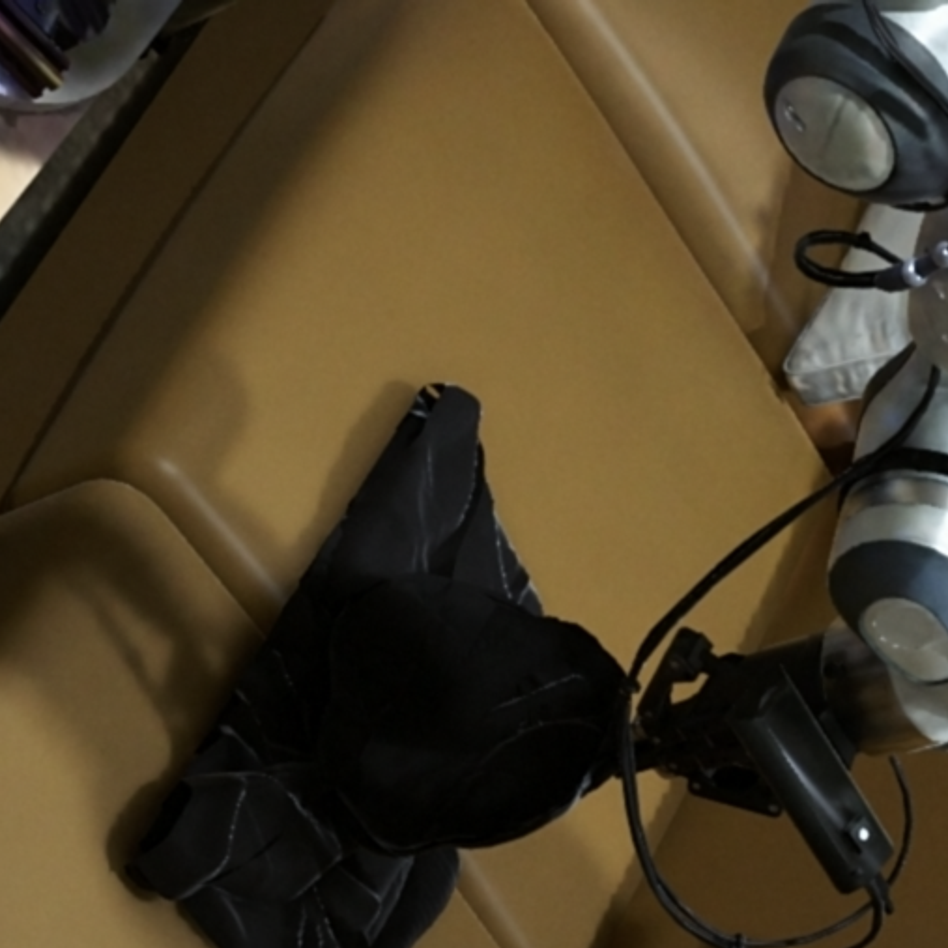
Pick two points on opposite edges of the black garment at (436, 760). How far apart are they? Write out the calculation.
Actual size ≈ 20.0 cm
Endpoints: (260, 648), (542, 827)
Size in pixels = √((542 − 260)² + (827 − 648)²) = 334 px
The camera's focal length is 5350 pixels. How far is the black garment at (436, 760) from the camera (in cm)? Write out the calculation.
Depth = focal length × actual size ÷ size in pixels = 5350 × 20.0 ÷ 334 = 320.4 cm
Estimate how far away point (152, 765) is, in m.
3.133
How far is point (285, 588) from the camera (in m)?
3.276
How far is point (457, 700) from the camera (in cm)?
324.2
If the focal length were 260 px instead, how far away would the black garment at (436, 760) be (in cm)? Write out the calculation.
Depth = focal length × actual size ÷ size in pixels = 260 × 20.0 ÷ 334 = 15.6 cm
